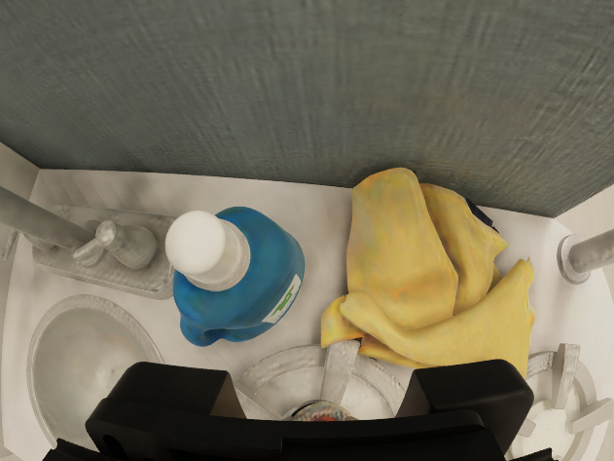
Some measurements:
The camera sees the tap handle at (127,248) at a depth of 177mm.
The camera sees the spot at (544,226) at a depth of 214mm.
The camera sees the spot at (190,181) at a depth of 235mm.
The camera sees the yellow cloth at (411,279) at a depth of 183mm.
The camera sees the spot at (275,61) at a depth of 116mm.
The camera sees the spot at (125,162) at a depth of 224mm.
